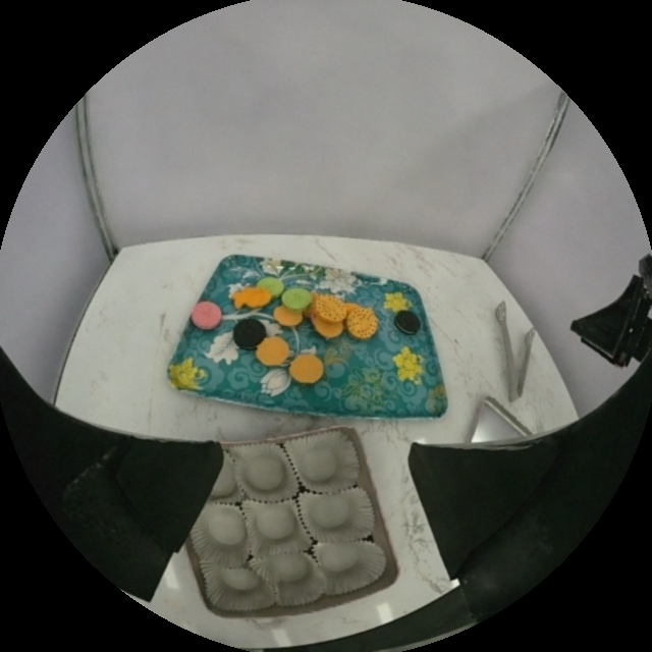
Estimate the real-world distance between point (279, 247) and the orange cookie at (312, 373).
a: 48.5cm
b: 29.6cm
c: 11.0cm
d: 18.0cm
b
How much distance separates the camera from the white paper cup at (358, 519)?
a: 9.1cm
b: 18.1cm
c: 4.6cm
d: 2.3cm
b
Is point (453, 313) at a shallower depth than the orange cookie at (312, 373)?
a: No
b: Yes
a
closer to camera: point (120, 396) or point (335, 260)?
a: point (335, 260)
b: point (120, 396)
b
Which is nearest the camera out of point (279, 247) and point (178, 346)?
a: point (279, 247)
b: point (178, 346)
b
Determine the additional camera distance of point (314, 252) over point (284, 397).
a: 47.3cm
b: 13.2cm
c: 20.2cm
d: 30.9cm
c
